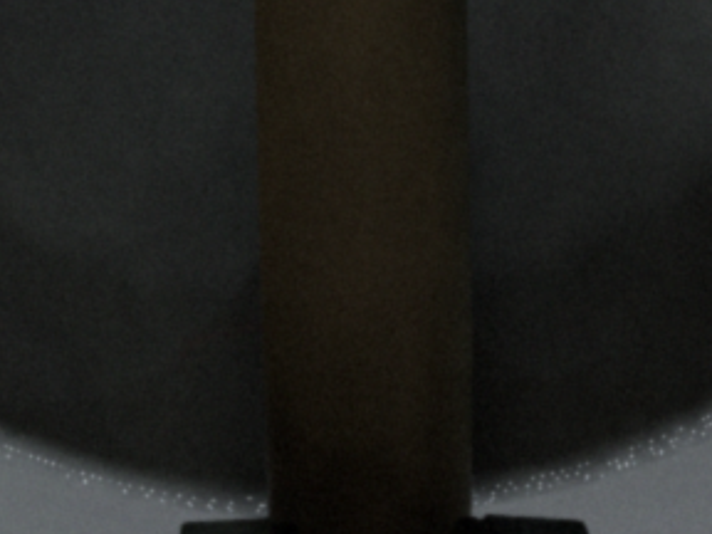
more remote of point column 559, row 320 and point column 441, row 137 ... point column 559, row 320
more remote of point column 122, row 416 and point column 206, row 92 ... point column 206, row 92
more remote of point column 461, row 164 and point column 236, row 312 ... point column 236, row 312
